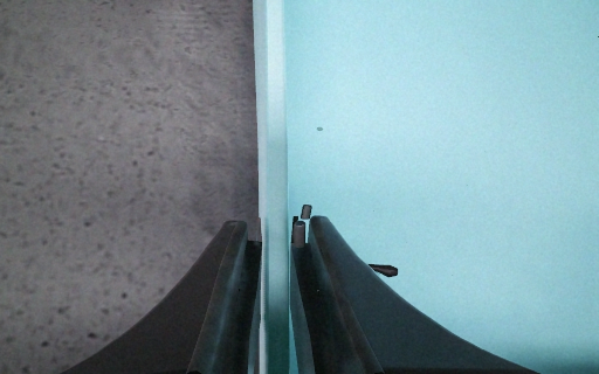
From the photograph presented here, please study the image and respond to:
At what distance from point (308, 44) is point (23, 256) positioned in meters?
0.144

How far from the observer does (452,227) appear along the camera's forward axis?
0.807 ft

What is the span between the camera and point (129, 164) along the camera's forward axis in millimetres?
242

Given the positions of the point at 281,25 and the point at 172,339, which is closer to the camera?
the point at 172,339

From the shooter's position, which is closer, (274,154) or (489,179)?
(274,154)

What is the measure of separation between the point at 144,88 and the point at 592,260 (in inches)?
7.81

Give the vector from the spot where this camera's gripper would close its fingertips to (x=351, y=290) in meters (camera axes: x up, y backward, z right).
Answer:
(-0.003, 0.043, 0.013)

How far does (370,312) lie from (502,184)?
0.611 ft

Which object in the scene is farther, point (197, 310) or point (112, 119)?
point (112, 119)

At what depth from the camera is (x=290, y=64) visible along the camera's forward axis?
0.263m

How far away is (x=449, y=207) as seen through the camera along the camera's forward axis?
249 mm

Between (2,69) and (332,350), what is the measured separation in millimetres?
213

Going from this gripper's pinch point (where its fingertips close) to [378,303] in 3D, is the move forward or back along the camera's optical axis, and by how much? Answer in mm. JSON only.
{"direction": "back", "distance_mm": 48}

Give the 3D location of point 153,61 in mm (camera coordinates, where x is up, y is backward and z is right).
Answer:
(54, -263, -63)

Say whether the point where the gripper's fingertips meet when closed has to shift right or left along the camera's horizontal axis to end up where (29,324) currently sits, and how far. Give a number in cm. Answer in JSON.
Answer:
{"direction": "left", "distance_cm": 8.9}

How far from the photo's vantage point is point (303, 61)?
265mm

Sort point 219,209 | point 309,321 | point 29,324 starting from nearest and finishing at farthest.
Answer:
point 309,321 → point 29,324 → point 219,209

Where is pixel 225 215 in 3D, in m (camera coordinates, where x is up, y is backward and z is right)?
(-0.011, -0.239, -0.029)

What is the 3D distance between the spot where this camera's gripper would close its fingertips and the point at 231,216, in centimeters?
10.3

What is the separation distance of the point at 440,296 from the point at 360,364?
0.555ft

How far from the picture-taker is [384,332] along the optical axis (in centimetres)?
8.1

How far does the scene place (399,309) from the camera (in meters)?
0.088

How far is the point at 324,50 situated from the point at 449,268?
108 mm

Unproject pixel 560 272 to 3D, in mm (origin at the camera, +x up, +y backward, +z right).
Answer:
(-35, -245, 105)

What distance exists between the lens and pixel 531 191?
257mm

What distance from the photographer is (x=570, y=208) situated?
0.256m

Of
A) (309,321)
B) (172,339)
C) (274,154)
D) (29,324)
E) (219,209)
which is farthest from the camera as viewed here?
(219,209)
